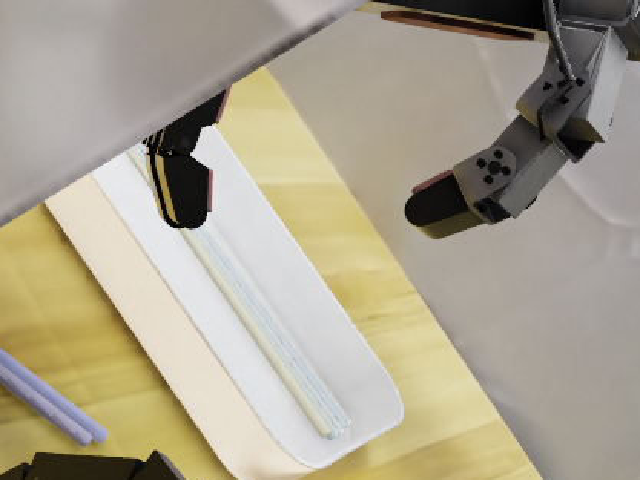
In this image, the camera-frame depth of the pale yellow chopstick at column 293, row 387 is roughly 116 cm.
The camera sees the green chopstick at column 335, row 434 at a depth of 116 cm.
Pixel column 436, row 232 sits 78 cm from the camera.
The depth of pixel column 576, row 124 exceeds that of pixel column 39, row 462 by 16 cm.
